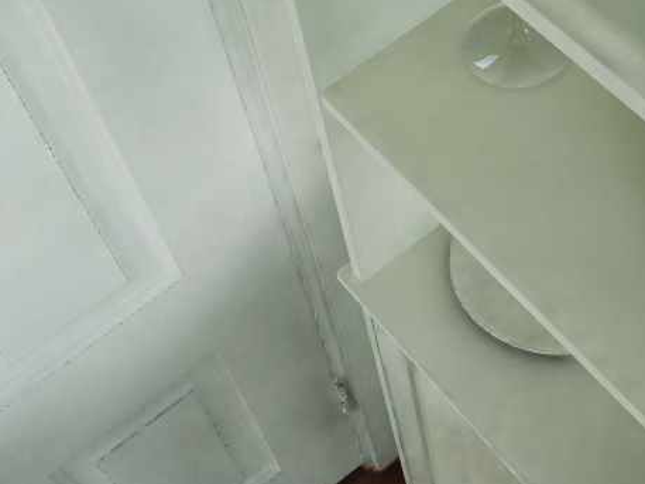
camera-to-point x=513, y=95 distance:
75.9cm
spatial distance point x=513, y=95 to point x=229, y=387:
72.1cm
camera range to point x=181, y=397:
133.4cm
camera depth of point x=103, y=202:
103.5cm
